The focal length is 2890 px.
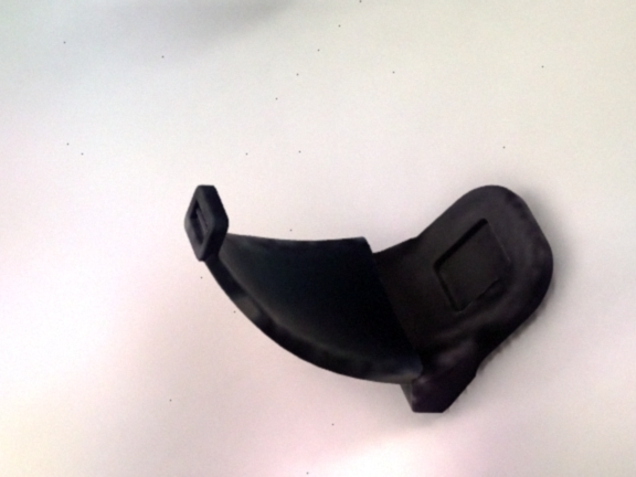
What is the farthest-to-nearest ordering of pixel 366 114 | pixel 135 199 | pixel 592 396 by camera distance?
1. pixel 135 199
2. pixel 366 114
3. pixel 592 396

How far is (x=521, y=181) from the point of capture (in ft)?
2.079

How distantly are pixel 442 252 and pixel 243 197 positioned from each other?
8.0cm

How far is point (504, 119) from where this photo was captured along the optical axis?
64.5 cm

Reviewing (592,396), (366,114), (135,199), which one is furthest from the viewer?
(135,199)

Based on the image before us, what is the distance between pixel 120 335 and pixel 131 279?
0.048 ft

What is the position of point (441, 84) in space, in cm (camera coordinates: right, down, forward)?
(2.8, -3.5, 66.4)

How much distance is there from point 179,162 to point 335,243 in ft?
0.303

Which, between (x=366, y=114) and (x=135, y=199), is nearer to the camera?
(x=366, y=114)

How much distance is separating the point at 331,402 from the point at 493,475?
0.056m

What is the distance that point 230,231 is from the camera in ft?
2.281

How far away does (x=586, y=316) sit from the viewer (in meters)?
0.605

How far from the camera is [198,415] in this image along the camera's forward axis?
67.7 centimetres

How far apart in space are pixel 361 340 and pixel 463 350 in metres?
0.022

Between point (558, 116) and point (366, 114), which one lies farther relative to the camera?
point (366, 114)

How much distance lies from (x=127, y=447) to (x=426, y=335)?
3.98 inches

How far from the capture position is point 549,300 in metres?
0.614

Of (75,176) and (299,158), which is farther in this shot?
(75,176)

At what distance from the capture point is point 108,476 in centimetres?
69.1

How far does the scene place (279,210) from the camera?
2.250 ft

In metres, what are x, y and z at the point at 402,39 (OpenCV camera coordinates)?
(0.020, -0.047, 0.680)

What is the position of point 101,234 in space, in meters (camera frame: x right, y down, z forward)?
(-0.055, -0.001, 0.730)

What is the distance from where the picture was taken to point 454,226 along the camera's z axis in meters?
0.633
